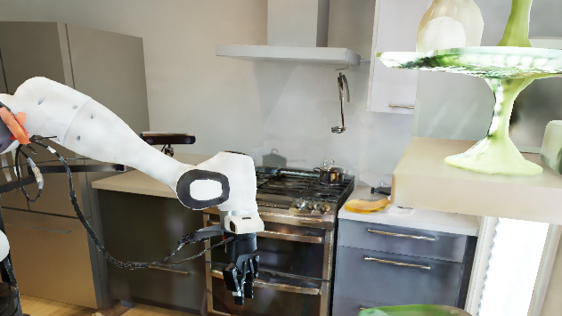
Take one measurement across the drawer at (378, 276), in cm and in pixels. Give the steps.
Physical size ~ 64.5 cm
Edge pixels: (335, 270), (457, 288)
Size in the image = sqrt((457 - 335)**2 + (288 - 270)**2) = 123 px
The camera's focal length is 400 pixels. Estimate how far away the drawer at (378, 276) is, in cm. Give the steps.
Depth = focal length * physical size / size in the image = 400 * 64.5 / 123 = 209.8 cm
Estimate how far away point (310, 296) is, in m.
2.226
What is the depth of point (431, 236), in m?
2.024
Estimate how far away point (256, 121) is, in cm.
273.4
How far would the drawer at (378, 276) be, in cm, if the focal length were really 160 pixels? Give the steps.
Depth = focal length * physical size / size in the image = 160 * 64.5 / 123 = 83.9 cm
